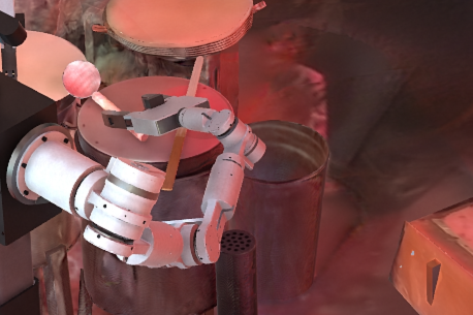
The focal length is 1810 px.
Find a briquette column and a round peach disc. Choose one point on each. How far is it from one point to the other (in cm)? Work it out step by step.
Briquette column: pixel (242, 300), depth ~ 453.2 cm
Round peach disc: pixel (182, 11), depth ~ 487.2 cm
Difference in the image plane ~ 76.1 cm
Depth difference = 487.2 - 453.2 = 34.0 cm
Total distance = sqrt(difference in the image plane**2 + depth difference**2) = sqrt(76.1**2 + 34.0**2) = 83.3 cm
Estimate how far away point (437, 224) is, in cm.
408.8
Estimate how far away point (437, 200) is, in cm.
547.3
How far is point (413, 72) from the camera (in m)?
6.048
